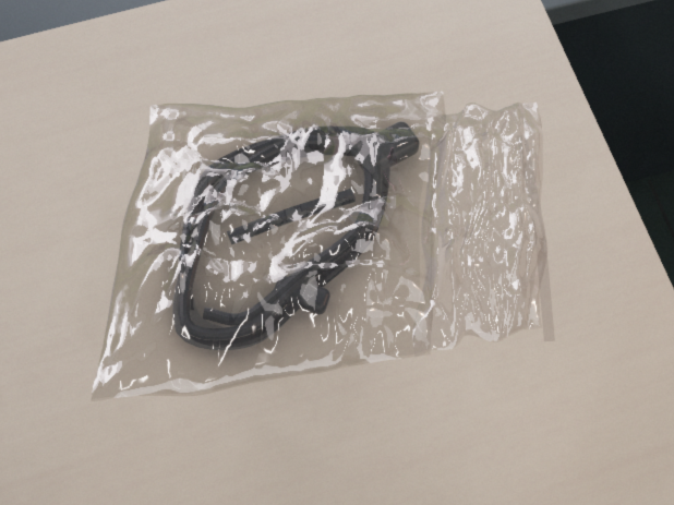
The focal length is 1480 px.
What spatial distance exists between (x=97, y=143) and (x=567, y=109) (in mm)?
271

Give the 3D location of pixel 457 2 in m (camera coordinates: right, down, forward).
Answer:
(0.073, -0.151, 0.887)

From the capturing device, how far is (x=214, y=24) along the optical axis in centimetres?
87.6

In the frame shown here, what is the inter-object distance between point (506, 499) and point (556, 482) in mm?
28

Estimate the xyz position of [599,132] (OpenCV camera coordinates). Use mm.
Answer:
(152, -69, 852)

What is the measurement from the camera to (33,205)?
82.3 centimetres

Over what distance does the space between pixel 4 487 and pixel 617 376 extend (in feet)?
1.06

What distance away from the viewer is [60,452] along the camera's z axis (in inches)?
30.16

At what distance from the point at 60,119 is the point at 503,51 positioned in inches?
10.26

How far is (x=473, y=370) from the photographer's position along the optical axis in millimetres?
790

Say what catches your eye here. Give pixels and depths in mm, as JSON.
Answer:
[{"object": "clear plastic bag", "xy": [319, 207], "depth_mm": 792}]

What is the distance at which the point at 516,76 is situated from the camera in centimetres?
86.6

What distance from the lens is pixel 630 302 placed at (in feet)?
2.65

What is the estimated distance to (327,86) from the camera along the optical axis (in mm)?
860

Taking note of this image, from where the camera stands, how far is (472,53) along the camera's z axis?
87.2cm
